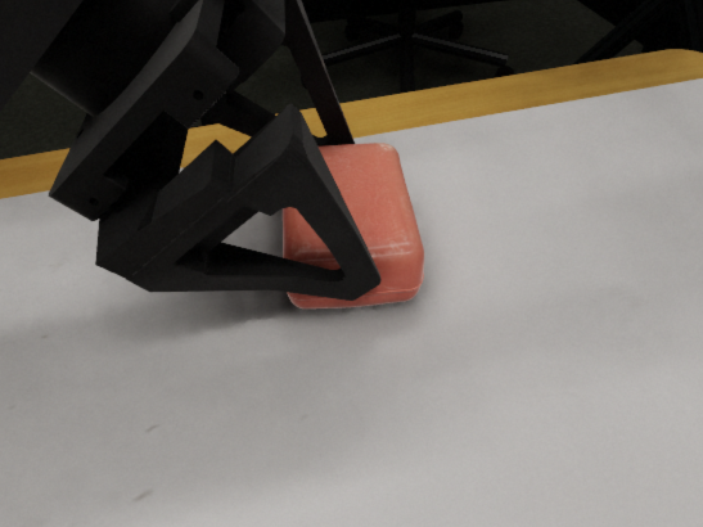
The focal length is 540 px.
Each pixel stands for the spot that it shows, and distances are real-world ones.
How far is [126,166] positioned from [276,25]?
0.206 ft

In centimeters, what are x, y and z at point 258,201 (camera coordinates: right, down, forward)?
(-2.4, -1.6, 13.5)

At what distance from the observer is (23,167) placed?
12.72 inches

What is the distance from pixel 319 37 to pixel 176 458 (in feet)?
6.52

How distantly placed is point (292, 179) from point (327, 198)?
0.01m

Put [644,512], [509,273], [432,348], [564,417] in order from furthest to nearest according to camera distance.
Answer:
[509,273] → [432,348] → [564,417] → [644,512]

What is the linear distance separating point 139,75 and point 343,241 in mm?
74

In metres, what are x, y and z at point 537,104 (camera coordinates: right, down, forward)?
(0.120, -0.103, 0.352)

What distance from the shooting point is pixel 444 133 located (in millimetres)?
298

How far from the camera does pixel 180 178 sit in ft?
0.48

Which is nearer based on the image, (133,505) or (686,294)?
(133,505)

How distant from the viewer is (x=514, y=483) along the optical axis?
16.3cm

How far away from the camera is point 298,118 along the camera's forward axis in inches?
5.34

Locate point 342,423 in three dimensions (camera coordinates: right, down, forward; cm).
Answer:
(-0.3, 5.3, 17.8)

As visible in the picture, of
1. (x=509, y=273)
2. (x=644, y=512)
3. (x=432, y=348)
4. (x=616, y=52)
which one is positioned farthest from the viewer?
(x=616, y=52)

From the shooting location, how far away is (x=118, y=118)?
0.424 feet

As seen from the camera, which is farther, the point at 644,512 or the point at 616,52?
the point at 616,52

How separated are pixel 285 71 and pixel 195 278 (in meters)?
1.75

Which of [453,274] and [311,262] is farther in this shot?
[453,274]

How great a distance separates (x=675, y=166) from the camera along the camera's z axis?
10.59 inches

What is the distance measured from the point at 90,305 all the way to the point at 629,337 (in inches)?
8.26

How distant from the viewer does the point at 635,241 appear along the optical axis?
0.766 feet

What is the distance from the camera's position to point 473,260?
229mm
